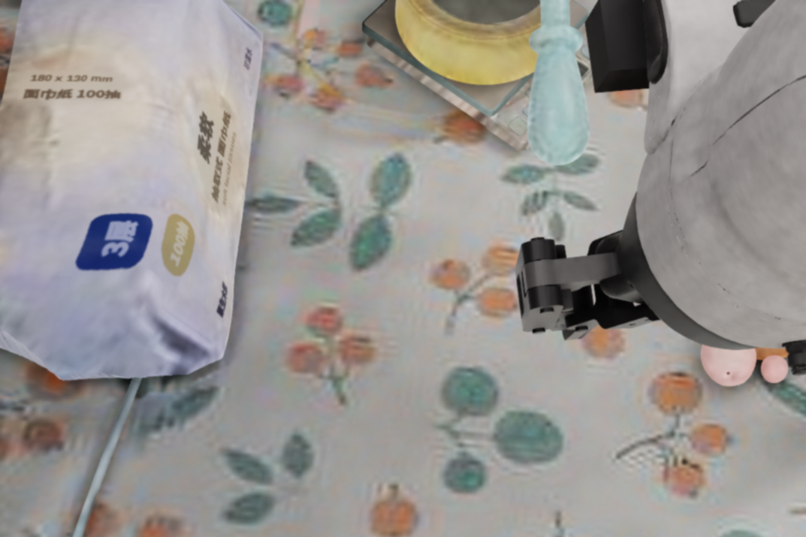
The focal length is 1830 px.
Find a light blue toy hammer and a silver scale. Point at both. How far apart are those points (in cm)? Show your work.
Light blue toy hammer: at (559, 77), depth ≈ 89.3 cm
Silver scale: at (494, 105), depth ≈ 104.5 cm
Difference in the image plane ≈ 3.1 cm
Depth difference = 104.5 − 89.3 = 15.2 cm
Distance = √(difference in the image plane² + depth difference²) = √(3.1² + 15.2²) = 15.5 cm
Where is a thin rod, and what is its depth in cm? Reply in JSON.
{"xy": [101, 465], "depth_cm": 93.2}
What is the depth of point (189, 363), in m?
0.950
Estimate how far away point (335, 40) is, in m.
1.085
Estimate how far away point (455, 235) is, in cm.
102.3
